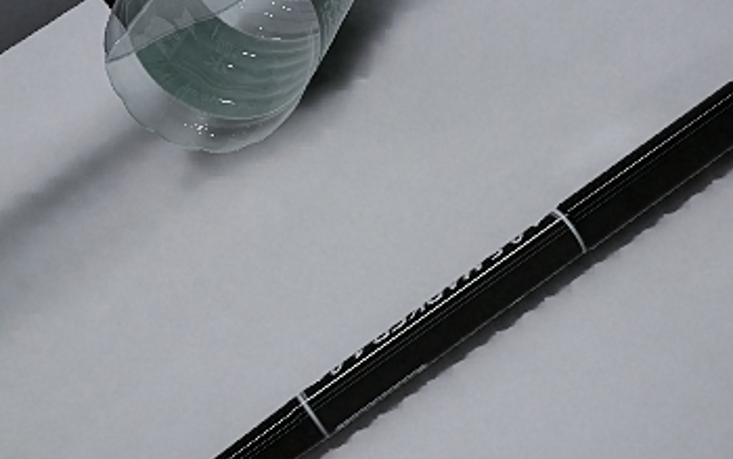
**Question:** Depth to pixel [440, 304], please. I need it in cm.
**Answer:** 30.5

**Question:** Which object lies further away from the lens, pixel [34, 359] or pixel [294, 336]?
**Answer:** pixel [34, 359]

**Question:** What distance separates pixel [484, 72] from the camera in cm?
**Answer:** 42.4

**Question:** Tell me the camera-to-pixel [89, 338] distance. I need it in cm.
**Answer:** 41.3

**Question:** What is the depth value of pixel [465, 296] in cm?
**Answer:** 30.4

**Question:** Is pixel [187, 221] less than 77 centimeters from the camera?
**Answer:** Yes.

